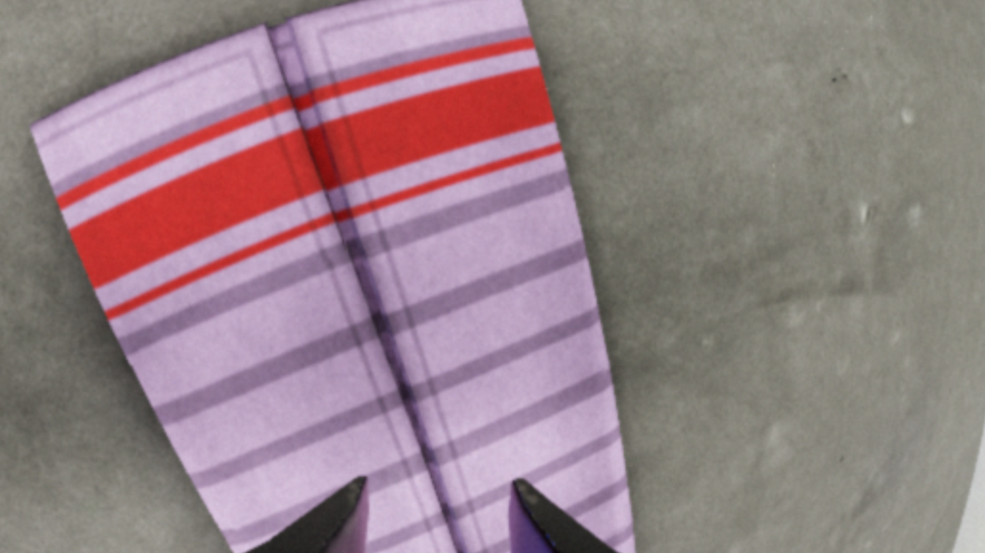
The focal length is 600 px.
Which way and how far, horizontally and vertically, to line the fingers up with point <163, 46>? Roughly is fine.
8 cm to the left, 11 cm up

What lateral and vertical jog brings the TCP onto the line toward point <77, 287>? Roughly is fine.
11 cm to the left, 4 cm up

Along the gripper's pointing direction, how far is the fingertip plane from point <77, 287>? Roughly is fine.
5 cm

